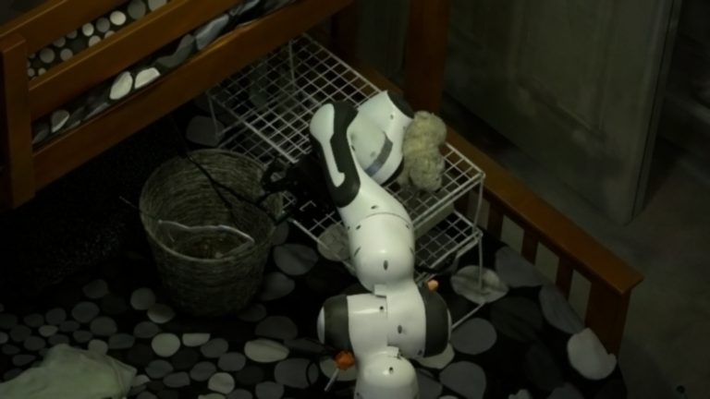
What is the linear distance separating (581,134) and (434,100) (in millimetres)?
1146

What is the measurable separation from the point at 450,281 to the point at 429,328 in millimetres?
969

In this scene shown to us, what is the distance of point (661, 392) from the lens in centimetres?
546.0

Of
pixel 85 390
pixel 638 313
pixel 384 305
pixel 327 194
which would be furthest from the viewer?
pixel 638 313

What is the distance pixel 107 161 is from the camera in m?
4.67

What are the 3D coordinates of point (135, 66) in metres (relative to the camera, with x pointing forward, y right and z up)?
(3.904, -0.380, 0.230)

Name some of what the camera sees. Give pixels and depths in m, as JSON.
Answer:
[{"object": "wire shelf", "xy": [229, 110], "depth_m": 4.463}, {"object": "black clothes hanger", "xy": [183, 152], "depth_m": 4.282}, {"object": "white clothes hanger", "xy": [163, 227], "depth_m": 4.396}]

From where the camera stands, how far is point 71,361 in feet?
14.30

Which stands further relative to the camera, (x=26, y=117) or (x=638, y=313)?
(x=638, y=313)

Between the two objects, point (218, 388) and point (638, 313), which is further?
point (638, 313)

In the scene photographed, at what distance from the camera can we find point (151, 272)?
4622 millimetres

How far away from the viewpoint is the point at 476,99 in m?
6.01

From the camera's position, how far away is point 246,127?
183.67 inches

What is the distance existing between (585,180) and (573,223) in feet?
4.18

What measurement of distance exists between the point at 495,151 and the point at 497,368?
60.74 inches

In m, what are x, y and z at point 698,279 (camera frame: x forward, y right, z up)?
(5.714, 0.870, -0.203)

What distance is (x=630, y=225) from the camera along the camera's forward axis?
5827 mm

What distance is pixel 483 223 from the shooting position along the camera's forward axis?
5806mm
